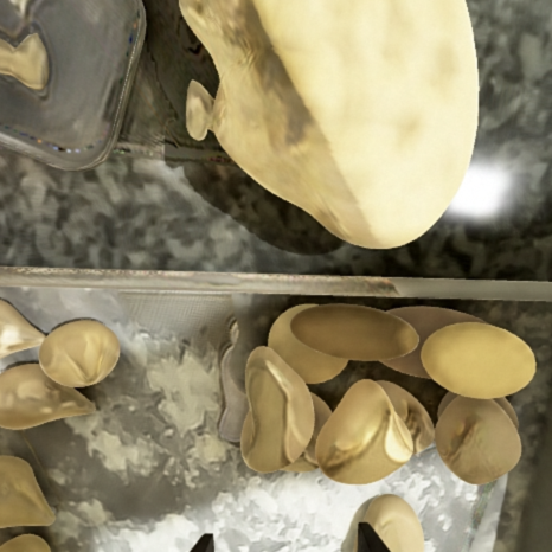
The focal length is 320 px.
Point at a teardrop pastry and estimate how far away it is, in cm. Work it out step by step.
Position in the image: (29, 408)
Opposite edges: (28, 363), (42, 423)
Span in pixels = √((42 − 28)² + (423 − 363)²) = 62 px
Actual span ≈ 3.0 cm
Depth = focal length × actual span / span in pixels = 320 × 3.0 / 62 = 15.5 cm
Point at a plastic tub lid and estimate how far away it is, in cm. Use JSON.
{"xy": [95, 57], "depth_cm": 14.7}
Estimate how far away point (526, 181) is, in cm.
16.0
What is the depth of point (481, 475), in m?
0.15
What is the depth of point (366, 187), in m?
0.11
